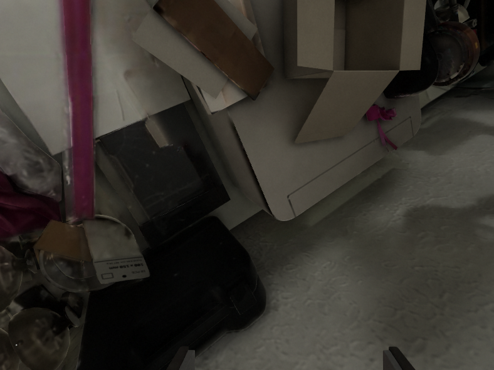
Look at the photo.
Question: The dark grey flat slab seen at 153,173 is on the left or the right of the end effector?
Answer: Left.

Question: Are the gripper fingertips closer than 30 cm to the open cardboard box seen at 354,54?
Answer: No.

Question: What's the offset between my fingertips and the flat brown rectangle seen at 198,25, per axis of my own frame?
Answer: Shift 8.7 cm to the left, 24.9 cm up and 15.3 cm forward.

Question: Which way should I jog the tool to line it up with point 182,322, left or right?
Answer: It's left for point 182,322.

Question: How far must I push the gripper forward so the fingertips line up with the long pink strip seen at 73,163?
Answer: Around 23.7 cm forward.

Question: Is moving up or moving down in the wrist cam view what aims the gripper at the dark grey flat slab seen at 153,173?
Answer: Up in the wrist-cam view.

Question: Give me the fingertip distance to point 114,77.
Answer: approx 40.7 cm

Question: Along the gripper's axis, how far is the dark grey flat slab seen at 153,173 ahead of the jaws?
Answer: Around 29.9 cm to go.

